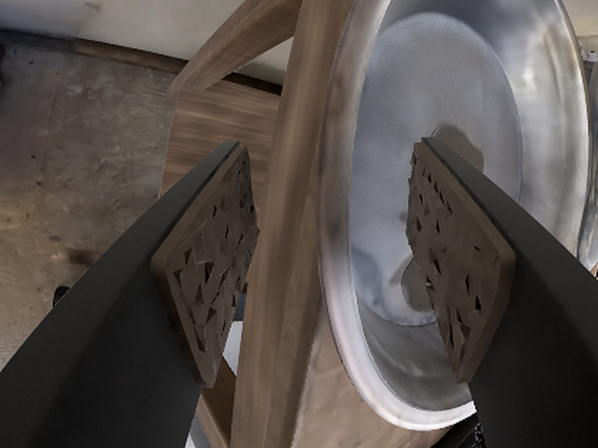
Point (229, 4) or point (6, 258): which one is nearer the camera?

point (229, 4)

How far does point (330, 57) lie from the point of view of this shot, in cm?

~13.5 centimetres

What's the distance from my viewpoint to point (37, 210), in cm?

~63.6 centimetres

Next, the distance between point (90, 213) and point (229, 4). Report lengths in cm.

~56.4 centimetres

